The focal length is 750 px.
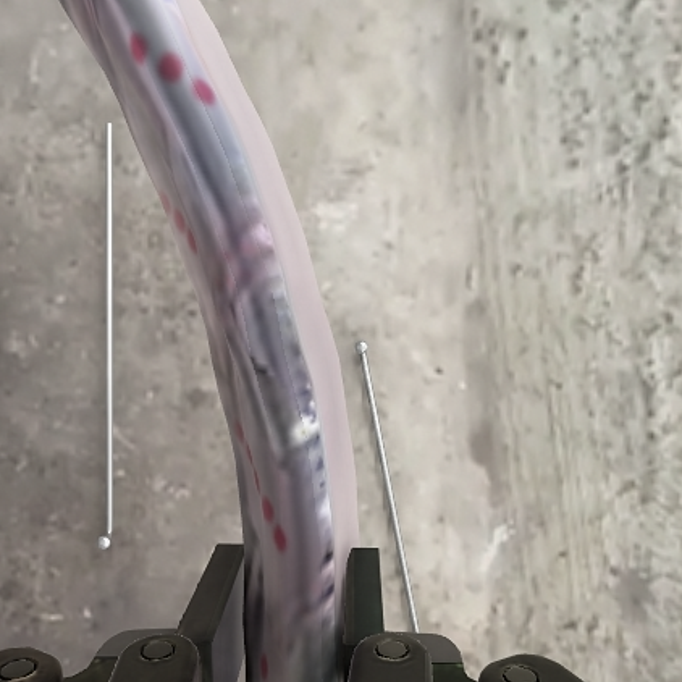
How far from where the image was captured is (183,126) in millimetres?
115

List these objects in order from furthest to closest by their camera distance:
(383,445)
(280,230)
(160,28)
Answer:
(383,445), (280,230), (160,28)

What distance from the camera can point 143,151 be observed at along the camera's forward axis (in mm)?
131

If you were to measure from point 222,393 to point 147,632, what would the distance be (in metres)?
0.04

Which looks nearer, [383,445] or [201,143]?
[201,143]

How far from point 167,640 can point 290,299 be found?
56 mm

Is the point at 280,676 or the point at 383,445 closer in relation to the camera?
the point at 280,676

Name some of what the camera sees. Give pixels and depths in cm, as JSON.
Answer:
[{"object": "thin metal rod", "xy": [385, 471], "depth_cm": 29.0}]

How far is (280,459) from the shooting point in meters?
0.12

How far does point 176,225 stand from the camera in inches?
5.16

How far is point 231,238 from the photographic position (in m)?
0.12

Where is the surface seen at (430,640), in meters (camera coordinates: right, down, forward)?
(0.015, 0.050, 0.126)

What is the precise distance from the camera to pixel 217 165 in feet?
0.38

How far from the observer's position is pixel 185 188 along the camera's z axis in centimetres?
12.0

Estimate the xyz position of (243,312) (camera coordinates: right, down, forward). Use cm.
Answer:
(-1.5, -0.4, 11.8)

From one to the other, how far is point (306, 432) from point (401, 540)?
0.19m

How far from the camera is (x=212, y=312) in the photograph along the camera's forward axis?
13.1 cm
